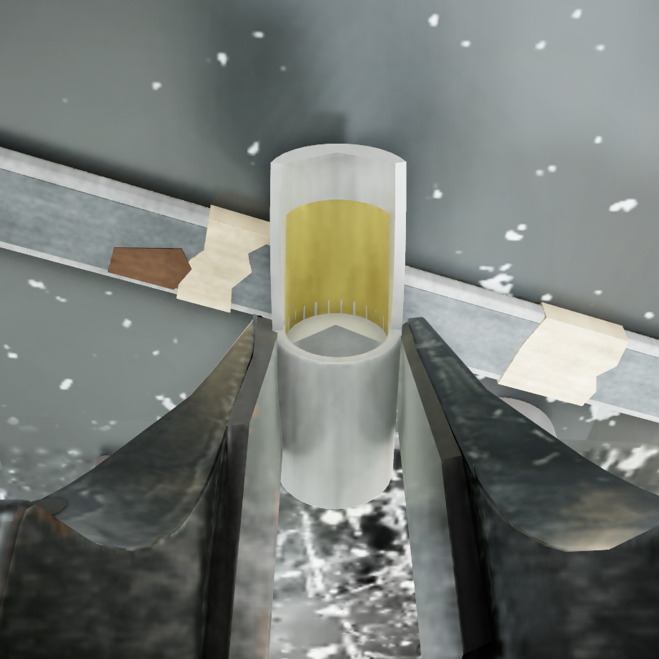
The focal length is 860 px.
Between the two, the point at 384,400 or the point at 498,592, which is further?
the point at 384,400

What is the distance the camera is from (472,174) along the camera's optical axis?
15.8 centimetres

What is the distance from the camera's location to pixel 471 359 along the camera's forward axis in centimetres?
18.1

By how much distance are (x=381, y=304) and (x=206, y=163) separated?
4.2 centimetres

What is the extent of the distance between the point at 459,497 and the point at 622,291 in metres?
0.103

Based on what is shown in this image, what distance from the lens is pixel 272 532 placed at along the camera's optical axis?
0.431ft

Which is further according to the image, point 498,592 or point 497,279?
point 497,279

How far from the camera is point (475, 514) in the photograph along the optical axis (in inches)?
3.37

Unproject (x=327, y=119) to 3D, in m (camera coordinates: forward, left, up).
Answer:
(0.150, 0.000, 0.037)

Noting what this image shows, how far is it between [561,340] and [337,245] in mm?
62

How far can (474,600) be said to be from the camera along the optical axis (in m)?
0.084

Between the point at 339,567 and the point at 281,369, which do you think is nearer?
the point at 281,369

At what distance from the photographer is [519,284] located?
0.175m

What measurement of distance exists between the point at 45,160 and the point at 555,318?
0.338ft

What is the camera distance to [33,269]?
16.9 cm

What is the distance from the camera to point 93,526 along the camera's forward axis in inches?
2.77

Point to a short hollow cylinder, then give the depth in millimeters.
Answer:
(323, 354), 152 millimeters

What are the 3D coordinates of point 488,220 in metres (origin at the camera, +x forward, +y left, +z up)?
(0.165, -0.031, 0.021)
